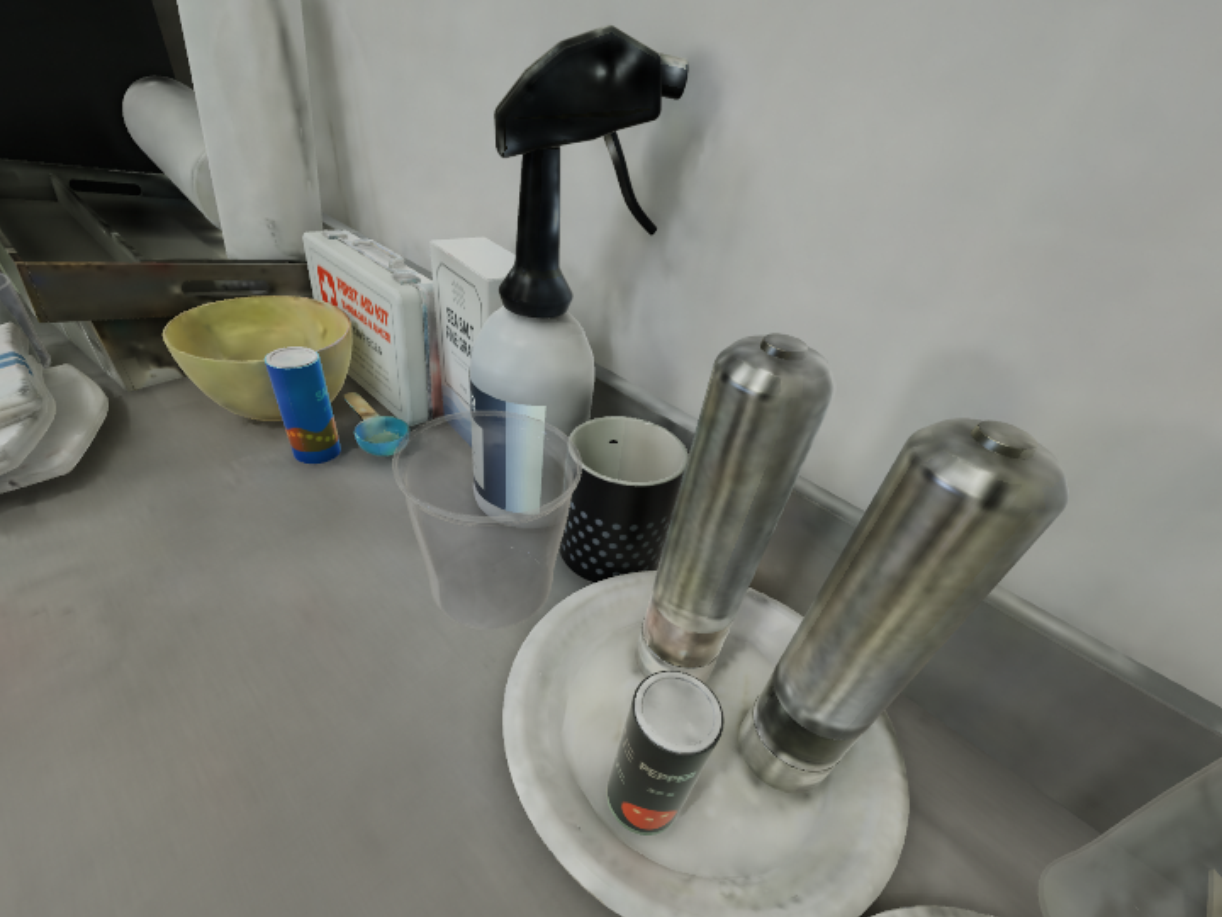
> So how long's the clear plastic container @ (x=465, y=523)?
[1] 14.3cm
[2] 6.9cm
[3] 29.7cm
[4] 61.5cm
[1] 14.3cm
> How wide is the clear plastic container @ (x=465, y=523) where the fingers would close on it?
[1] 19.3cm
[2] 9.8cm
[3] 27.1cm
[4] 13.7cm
[2] 9.8cm
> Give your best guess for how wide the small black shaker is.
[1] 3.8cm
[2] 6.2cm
[1] 3.8cm
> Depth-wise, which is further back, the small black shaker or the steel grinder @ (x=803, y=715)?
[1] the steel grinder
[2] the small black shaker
[1] the steel grinder
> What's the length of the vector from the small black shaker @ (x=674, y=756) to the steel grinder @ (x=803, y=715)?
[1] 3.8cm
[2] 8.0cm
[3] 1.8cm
[2] 8.0cm
